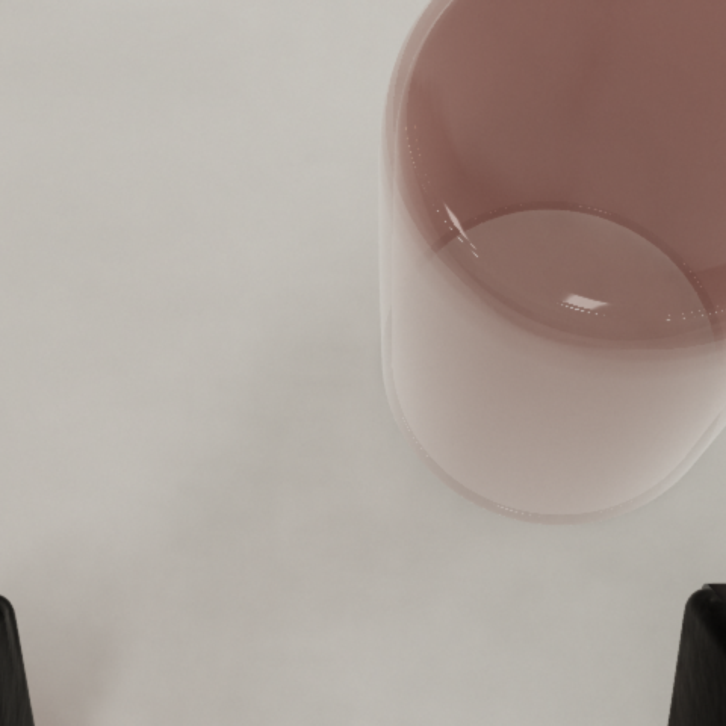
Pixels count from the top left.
In the gripper's camera frame: up or down to point at point (339, 129)?
Up.

How far from the tips of my gripper is point (533, 622)? [cm]
About 10.2 cm.

how far forward must the claw go to be level with point (339, 129)
[cm]
About 15.0 cm.

Compute the lateral displacement of point (339, 129) from the center of the fingertips. [cm]
Left 0.5 cm.

